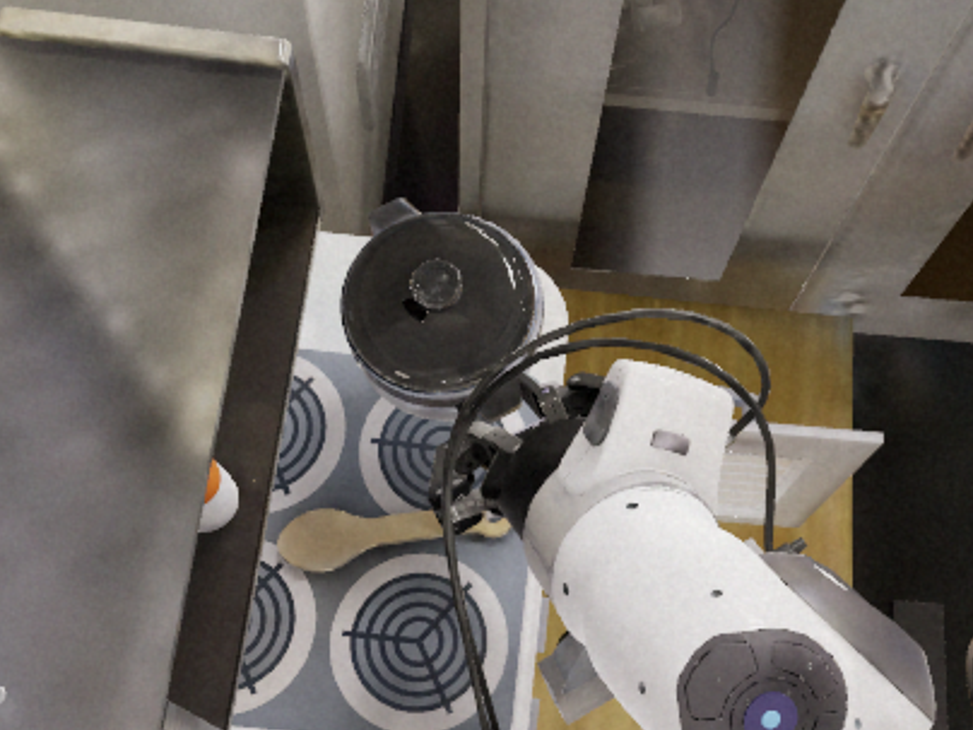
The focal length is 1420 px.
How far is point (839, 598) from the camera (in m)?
0.622
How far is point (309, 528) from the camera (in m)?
0.959
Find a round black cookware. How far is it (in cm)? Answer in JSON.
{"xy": [453, 275], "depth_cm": 85.1}
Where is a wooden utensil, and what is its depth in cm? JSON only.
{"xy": [302, 548], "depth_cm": 95.4}
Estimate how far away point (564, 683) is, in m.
0.721
